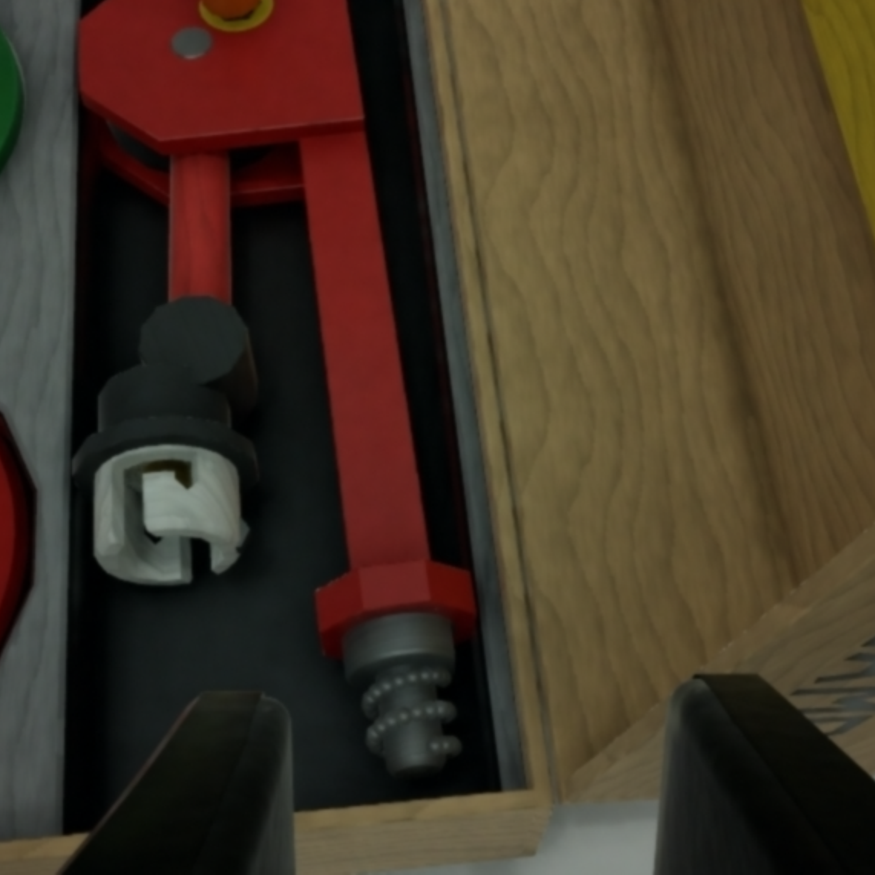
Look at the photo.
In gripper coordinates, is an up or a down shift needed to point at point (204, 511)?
down
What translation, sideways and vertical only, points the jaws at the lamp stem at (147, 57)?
left by 6.1 cm; up by 2.8 cm
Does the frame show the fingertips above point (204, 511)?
no
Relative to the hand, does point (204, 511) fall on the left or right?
left
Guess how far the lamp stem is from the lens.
about 28.6 cm
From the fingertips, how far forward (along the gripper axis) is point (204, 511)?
about 13.8 cm
